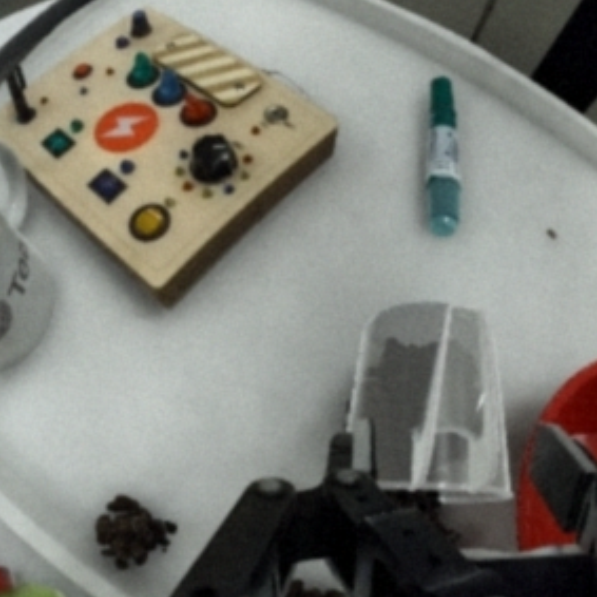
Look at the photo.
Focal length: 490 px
What's the distance to the jug near (456, 416) from the camera position? I need it in meters. Reply in plain English. From where the picture was taken, the jug near (456, 416) is about 0.162 meters away.
What's the range from the camera to the spot at pixel (32, 557)? I need it in meters. Reply in plain English. The spot at pixel (32, 557) has a depth from the camera of 0.220 meters.
quick q: the spot at pixel (140, 110) farther from cam than the spot at pixel (579, 13)? Return a boolean. False
For the spot at pixel (416, 566) and the spot at pixel (197, 290), whose distance to the camera is larger? Reply in plain English. Between the spot at pixel (416, 566) and the spot at pixel (197, 290), the object deeper in the scene is the spot at pixel (197, 290).
the depth at the wooden busy board near (146, 195)? I need it in meters. Reply in plain English. Measured from the camera, the wooden busy board near (146, 195) is 0.261 meters away.
quick check: the spot at pixel (64, 349) or the spot at pixel (545, 488) closer to cam? Reply in plain English. The nearer to the camera, of the spot at pixel (64, 349) and the spot at pixel (545, 488), is the spot at pixel (545, 488).
